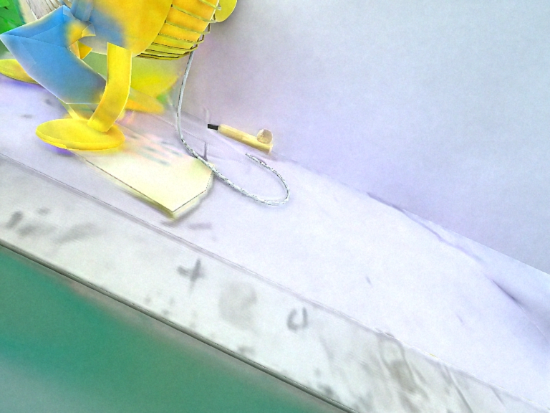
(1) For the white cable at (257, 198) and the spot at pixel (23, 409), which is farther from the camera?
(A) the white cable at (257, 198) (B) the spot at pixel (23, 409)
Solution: (A)
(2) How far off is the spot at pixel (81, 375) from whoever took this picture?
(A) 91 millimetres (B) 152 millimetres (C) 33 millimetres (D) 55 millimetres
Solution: (A)
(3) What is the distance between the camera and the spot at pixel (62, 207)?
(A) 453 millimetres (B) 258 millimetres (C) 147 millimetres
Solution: (C)
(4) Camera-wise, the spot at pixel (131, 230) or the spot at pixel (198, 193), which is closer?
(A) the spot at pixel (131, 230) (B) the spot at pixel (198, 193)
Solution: (A)
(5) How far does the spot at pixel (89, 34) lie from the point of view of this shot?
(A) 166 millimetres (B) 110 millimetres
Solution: (A)
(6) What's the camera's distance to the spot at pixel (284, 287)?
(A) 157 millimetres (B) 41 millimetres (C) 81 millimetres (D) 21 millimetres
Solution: (A)
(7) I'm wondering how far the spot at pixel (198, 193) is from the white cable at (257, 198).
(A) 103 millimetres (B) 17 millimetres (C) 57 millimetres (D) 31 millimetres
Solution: (C)
